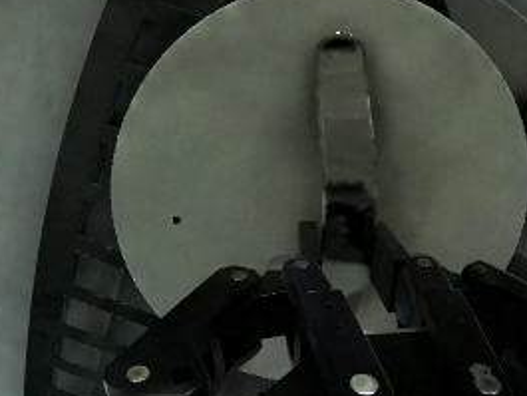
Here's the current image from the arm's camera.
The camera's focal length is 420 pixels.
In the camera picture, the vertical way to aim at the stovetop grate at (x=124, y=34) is up.
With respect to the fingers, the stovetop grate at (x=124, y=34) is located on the left.
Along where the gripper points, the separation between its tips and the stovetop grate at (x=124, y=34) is six centimetres.
